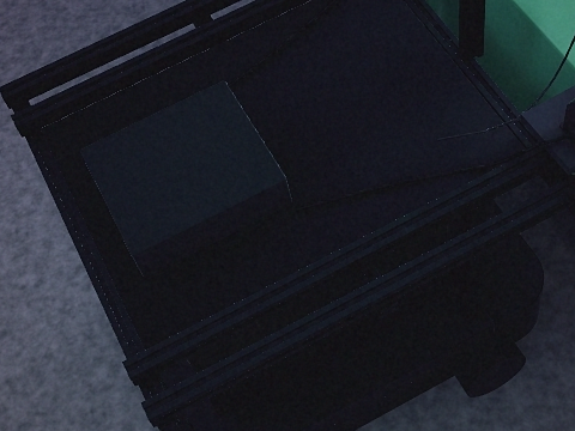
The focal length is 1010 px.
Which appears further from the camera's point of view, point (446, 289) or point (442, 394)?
point (442, 394)

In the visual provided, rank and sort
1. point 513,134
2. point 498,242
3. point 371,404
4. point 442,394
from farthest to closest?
point 442,394 → point 371,404 → point 513,134 → point 498,242

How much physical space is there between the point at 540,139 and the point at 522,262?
1.871ft

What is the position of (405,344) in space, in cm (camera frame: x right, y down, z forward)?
(22.4, 24.4, 190.8)

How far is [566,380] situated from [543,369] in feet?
0.17

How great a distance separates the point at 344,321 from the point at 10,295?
46.52 inches

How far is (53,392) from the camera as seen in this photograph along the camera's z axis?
2237 millimetres

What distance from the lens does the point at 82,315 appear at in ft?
7.64

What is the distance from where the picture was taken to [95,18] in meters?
2.82

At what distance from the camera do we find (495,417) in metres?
2.06

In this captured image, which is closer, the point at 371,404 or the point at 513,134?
the point at 513,134

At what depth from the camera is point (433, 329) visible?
1.92 meters

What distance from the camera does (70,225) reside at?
163.1 centimetres

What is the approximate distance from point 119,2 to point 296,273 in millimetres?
1590

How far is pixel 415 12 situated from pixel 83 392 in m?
1.10

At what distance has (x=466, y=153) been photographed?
1589 millimetres

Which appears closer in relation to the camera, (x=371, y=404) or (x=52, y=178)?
(x=52, y=178)

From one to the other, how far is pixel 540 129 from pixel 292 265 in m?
0.42

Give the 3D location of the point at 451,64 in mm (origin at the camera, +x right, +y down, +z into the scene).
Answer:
(274, -254, 1688)

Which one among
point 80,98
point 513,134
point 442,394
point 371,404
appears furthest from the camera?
point 442,394

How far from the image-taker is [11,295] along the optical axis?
7.823 feet

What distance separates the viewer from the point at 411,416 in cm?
209.2

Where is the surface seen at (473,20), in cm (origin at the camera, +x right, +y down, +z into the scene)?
(29.8, -31.2, 161.0)
